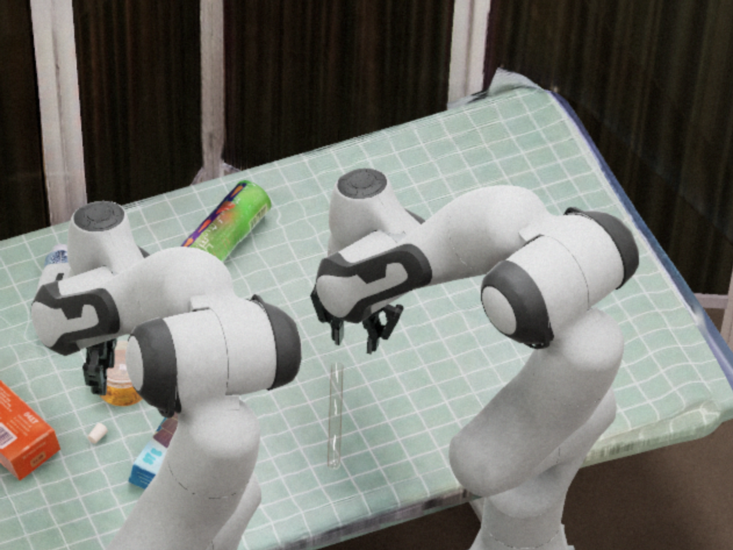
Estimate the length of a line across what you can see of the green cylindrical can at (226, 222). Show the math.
Physical size ≈ 6.3 cm
Edges: (213, 210), (243, 238)
Size in pixels = √((243 - 213)² + (238 - 210)²) = 41 px
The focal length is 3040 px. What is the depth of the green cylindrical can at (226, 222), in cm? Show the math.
Distance from the camera = focal length × physical size / size in pixels = 3040 × 6.3 / 41 = 467.1 cm
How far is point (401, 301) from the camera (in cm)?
469.0
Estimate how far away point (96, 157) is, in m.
4.984
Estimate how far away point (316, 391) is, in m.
4.566
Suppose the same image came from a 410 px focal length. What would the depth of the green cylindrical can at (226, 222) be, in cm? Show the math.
Distance from the camera = focal length × physical size / size in pixels = 410 × 6.3 / 41 = 63.0 cm
